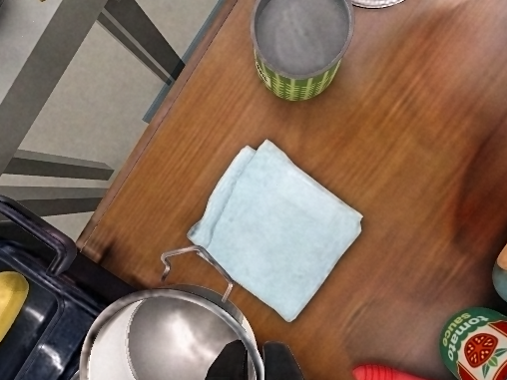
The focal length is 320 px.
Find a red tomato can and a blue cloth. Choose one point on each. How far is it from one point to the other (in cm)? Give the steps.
Red tomato can: pixel (486, 355), depth ≈ 20.7 cm
Blue cloth: pixel (281, 242), depth ≈ 25.3 cm
Gap in the image plane ≈ 14.9 cm
Depth gap = 25.3 − 20.7 = 4.6 cm
Straight-line distance = √(gap in the image plane² + depth gap²) = √(14.9² + 4.6²) = 15.6 cm
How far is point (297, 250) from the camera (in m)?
0.253
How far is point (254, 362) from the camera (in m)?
0.149
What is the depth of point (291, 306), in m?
0.255
